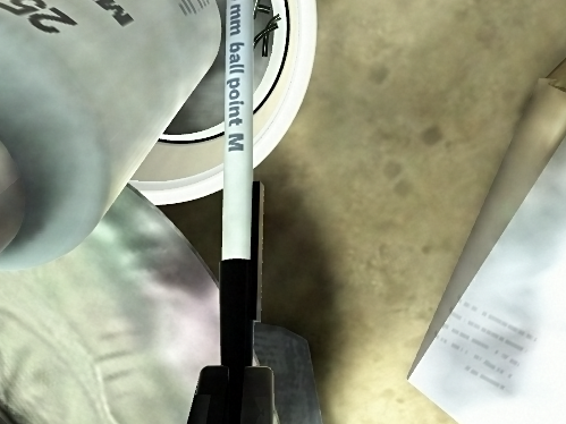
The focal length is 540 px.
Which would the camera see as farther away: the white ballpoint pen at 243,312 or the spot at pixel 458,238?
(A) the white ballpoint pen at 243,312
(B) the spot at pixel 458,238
B
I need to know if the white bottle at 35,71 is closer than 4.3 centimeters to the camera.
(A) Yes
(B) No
B
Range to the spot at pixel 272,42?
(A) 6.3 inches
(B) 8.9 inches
B
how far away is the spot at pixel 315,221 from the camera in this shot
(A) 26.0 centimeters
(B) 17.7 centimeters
A
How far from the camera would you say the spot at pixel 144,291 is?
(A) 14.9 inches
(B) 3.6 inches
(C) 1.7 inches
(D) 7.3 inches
D
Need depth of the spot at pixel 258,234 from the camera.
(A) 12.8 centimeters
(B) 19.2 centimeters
A
